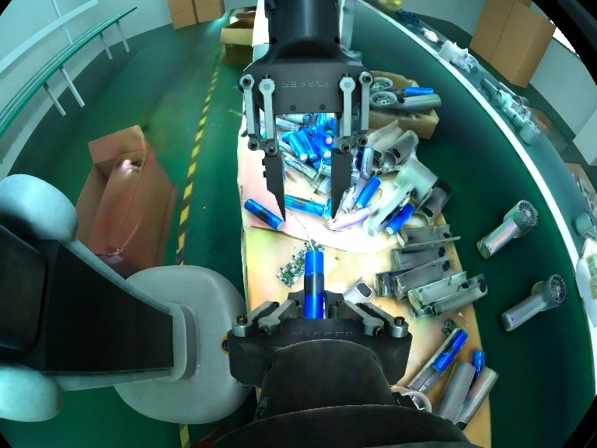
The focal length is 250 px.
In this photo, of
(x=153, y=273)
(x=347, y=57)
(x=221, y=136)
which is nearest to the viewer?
(x=347, y=57)

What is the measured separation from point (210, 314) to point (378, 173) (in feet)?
2.032

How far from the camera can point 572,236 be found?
34.4 cm

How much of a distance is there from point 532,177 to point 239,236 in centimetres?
112.5

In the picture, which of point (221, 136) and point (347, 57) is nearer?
point (347, 57)

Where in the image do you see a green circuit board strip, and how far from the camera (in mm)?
[295,265], 338 mm

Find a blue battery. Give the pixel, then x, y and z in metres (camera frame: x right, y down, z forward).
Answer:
(316,289), at (0.016, 0.057, 0.211)

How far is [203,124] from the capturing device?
60.50 inches

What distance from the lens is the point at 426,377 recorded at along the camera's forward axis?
256mm

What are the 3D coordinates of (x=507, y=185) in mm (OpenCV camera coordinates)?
(468, -86, 419)

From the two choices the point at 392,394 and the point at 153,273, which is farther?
the point at 153,273

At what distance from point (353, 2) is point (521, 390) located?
40.49 inches

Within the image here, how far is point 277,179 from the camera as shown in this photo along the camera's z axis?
0.185 m

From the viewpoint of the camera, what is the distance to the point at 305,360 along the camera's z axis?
73mm

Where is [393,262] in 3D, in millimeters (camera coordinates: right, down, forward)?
(132, 53, 328)

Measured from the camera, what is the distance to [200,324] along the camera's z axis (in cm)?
68.0

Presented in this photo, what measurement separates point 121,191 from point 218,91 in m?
1.250

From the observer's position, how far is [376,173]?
39.7 cm

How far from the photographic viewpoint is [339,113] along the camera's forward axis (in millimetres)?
181
